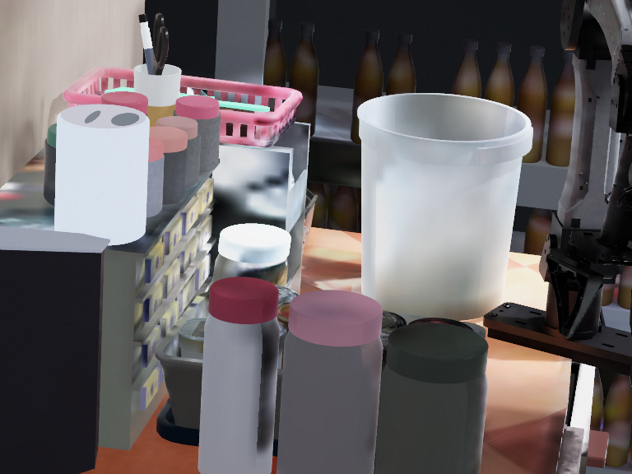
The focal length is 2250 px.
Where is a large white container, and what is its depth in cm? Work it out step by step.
Position in the image: (414, 183)
Edges: (361, 195), (514, 215)
Apparent size = √((514 − 361)² + (215 − 195)²) = 154 px
Physical size ≈ 18.2 cm
Depth = focal length × physical size ÷ apparent size = 2250 × 18.2 ÷ 154 = 265.9 cm
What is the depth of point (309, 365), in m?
2.125
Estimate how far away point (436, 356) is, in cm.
209.9
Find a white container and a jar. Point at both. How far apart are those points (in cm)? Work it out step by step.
White container: at (96, 147), depth ≈ 218.3 cm
Jar: at (344, 422), depth ≈ 214.1 cm
Offset across the image ≈ 35.5 cm
Depth offset = 218.3 − 214.1 = 4.2 cm
Distance = √(offset across the image² + depth offset²) = √(35.5² + 4.2²) = 35.7 cm
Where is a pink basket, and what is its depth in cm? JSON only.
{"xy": [267, 127], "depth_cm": 250.6}
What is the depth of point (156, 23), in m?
2.441
